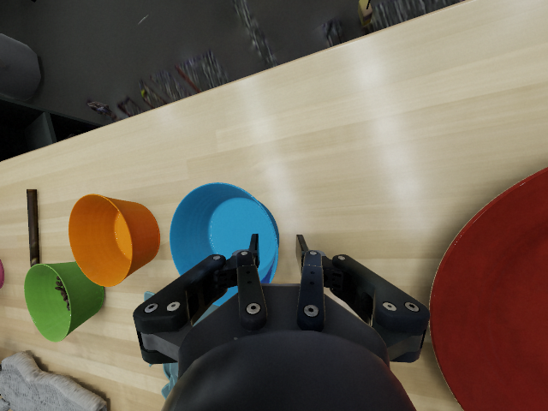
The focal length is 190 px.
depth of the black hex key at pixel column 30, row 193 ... 34.9 centimeters
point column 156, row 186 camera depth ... 26.5 centimeters
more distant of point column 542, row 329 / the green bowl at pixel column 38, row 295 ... The green bowl at pixel column 38, row 295
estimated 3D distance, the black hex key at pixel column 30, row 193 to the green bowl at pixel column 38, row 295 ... 18.4 centimeters
